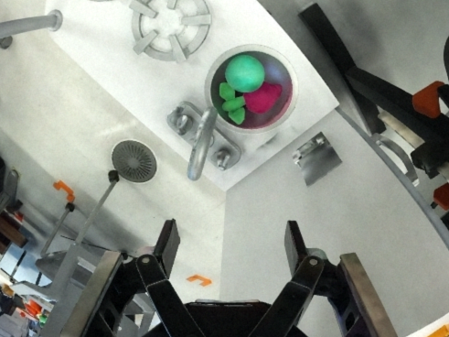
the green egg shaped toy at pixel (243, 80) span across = 65 millimeters
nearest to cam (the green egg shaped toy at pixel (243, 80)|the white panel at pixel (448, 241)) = the white panel
